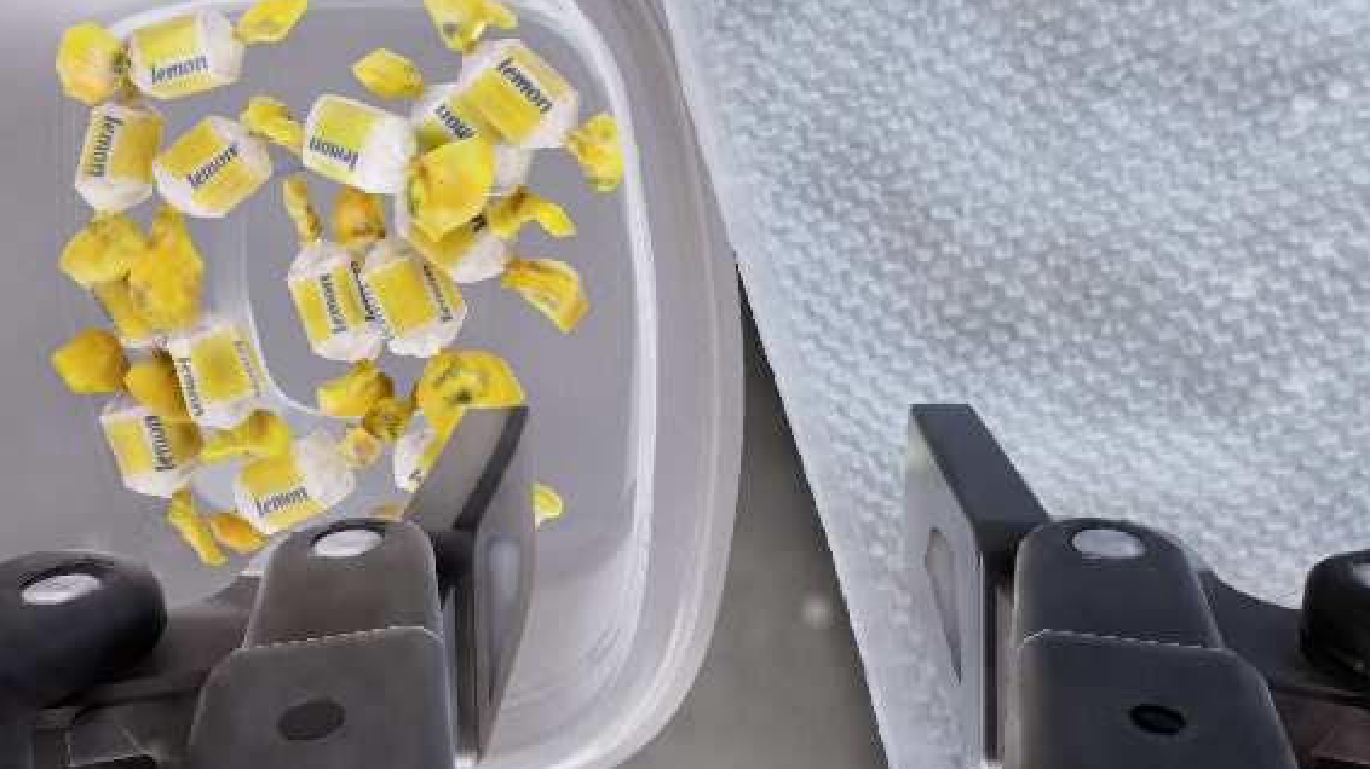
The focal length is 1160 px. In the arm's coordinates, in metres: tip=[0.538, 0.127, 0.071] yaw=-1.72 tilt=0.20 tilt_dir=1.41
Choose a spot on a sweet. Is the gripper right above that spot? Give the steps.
Sweet: at (528, 97)
Going straight down, the gripper lands at: (809, 302)
Error right in the image ~ -0.053 m
Error up in the image ~ 0.039 m
Image right, in the arm's axes = (cos(yaw), sin(yaw)) = (cos(-1.72), sin(-1.72)) = (-0.149, -0.989)
Image up, in the arm's axes = (-sin(yaw), cos(yaw)) = (0.989, -0.149)
Move = error right * image right + error up * image up = -0.053 * (-0.149, -0.989) + 0.039 * (0.989, -0.149) = (0.046, 0.047) m
New position = tip + move = (0.538, 0.127) + (0.046, 0.047) = (0.584, 0.174) m
Distance to move = sqrt(0.046**2 + 0.047**2) = 0.066 m
Lined up (within 0.02 m)? 0.066 >= 0.02, so no
